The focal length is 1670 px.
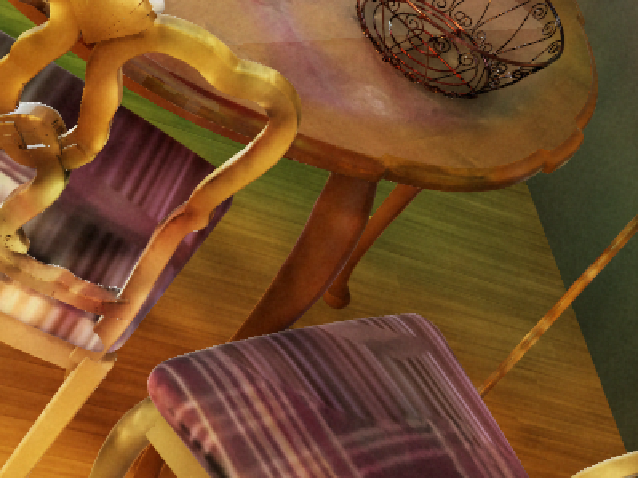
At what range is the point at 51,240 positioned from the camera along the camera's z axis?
6.628ft

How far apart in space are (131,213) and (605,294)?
4.889 ft

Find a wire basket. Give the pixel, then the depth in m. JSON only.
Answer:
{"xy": [541, 66], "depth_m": 2.106}

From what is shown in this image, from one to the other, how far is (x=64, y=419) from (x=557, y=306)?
0.808m

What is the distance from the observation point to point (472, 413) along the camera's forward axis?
2.227 metres

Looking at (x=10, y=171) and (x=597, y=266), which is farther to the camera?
(x=597, y=266)

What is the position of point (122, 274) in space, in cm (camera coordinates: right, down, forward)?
(-24.1, 4.3, 205.0)

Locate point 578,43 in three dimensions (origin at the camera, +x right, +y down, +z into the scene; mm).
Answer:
(389, -293, 2501)

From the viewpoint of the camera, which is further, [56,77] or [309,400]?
[56,77]

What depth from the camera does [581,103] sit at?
2367mm

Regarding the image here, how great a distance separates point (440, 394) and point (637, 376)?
1109 millimetres

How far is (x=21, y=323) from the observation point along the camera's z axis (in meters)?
1.994

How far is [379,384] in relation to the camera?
2.158m

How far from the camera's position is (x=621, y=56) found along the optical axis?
11.605 ft

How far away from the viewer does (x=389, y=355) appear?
2.215m

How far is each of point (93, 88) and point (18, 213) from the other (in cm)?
21.8

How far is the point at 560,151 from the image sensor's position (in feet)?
7.349

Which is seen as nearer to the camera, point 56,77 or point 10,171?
point 10,171
